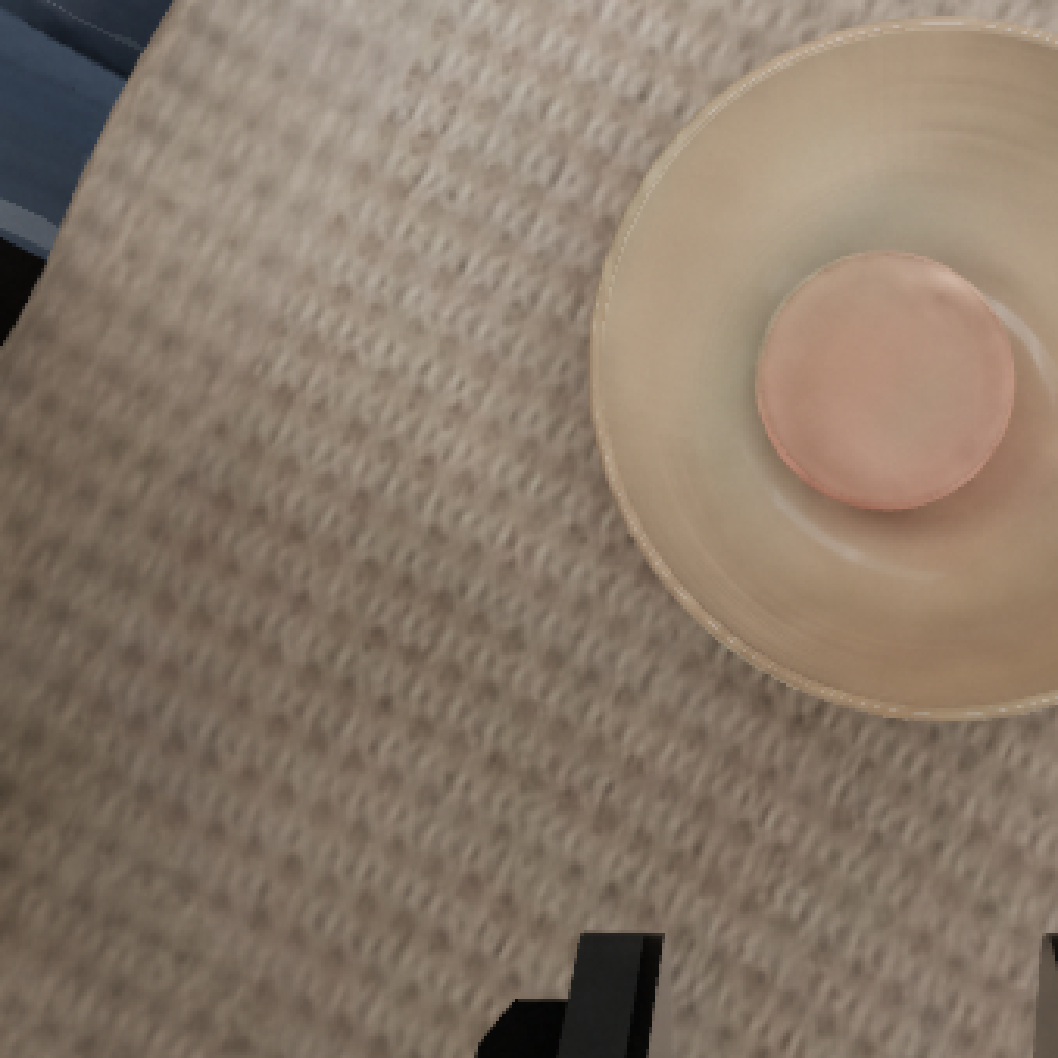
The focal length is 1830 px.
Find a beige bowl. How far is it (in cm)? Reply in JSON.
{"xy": [912, 622], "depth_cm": 33.5}
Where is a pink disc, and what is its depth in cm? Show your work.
Position in the image: (875, 366)
Endpoints: (755, 379), (1014, 379)
Size in the image = 1014 - 755 = 259 px
True size: about 4.9 cm
Depth = focal length * true size / size in the image = 1830 * 4.9 / 259 = 34.6 cm
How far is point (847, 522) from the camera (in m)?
0.346
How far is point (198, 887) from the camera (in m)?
0.348
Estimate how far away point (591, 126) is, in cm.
36.3
